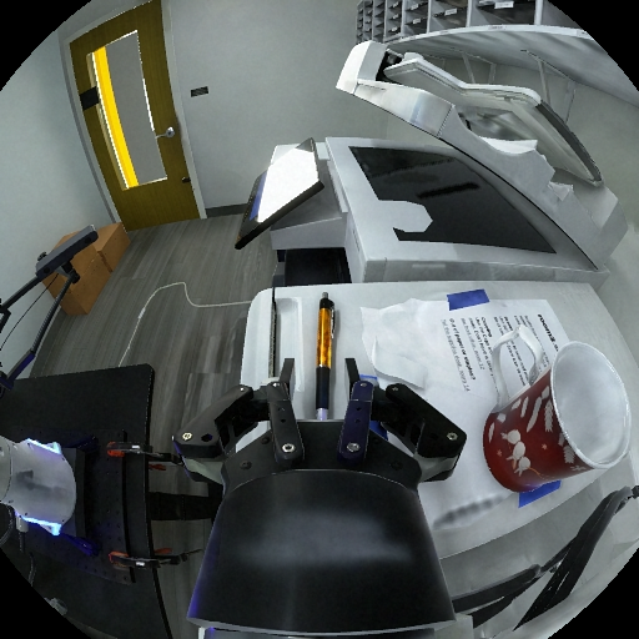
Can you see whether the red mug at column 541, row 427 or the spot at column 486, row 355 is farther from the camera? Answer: The spot at column 486, row 355
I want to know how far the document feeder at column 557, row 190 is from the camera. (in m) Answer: 0.225 meters
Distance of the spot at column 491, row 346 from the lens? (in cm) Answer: 23.9 centimeters
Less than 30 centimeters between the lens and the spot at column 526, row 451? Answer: Yes
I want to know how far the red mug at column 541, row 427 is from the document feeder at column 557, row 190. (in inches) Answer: 12.2 inches
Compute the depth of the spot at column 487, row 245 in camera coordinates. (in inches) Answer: 12.7 inches
